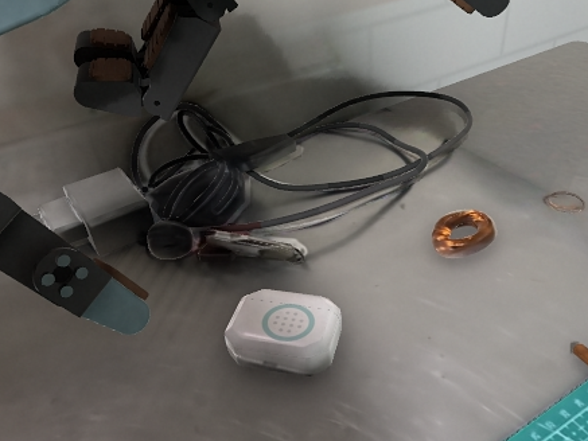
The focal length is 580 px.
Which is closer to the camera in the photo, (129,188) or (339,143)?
(129,188)

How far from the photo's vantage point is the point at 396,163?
1.411 feet

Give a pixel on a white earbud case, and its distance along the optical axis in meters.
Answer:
(304, 332), 0.276 meters

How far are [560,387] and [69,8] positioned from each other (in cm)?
35.4

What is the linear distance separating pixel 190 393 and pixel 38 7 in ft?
0.602

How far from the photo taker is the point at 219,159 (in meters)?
0.406

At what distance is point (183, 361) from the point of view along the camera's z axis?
11.71 inches

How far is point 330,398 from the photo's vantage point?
271 mm

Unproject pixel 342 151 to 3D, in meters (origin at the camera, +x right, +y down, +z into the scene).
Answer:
(0.038, -0.054, 0.449)

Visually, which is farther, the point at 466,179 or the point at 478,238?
the point at 466,179

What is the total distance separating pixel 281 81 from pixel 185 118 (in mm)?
85

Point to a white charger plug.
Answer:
[123,211]

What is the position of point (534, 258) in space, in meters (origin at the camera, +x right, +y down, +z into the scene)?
(0.144, 0.023, 0.336)

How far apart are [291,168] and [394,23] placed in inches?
6.90

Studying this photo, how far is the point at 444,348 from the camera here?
11.36 inches

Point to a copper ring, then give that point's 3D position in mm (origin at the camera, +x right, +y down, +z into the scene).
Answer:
[489,226], at (119, 4, 345)

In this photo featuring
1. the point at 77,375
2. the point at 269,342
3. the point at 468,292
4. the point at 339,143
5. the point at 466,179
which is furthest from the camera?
the point at 339,143

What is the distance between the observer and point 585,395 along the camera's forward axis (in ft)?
0.840

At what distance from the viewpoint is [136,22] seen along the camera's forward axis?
396mm

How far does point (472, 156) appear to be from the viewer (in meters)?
0.430
